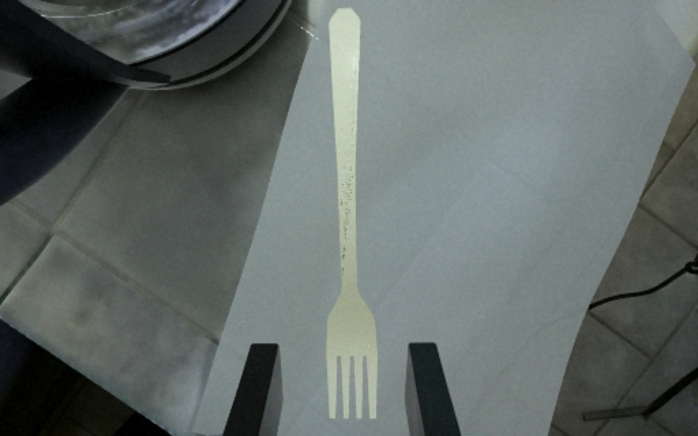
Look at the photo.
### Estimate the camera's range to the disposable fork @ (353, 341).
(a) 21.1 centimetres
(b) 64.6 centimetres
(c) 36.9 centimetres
(a) 21.1 centimetres

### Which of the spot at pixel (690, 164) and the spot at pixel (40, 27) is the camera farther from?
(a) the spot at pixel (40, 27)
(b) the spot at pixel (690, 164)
(b) the spot at pixel (690, 164)

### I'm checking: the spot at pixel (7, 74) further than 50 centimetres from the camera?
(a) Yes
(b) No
(b) No

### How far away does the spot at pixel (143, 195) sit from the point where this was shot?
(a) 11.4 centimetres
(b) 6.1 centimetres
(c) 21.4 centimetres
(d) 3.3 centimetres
(c) 21.4 centimetres

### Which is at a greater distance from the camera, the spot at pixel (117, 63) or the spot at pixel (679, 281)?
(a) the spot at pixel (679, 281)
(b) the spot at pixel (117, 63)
(a) the spot at pixel (679, 281)

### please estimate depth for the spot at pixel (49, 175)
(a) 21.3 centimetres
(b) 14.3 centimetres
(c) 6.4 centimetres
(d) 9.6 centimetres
(a) 21.3 centimetres

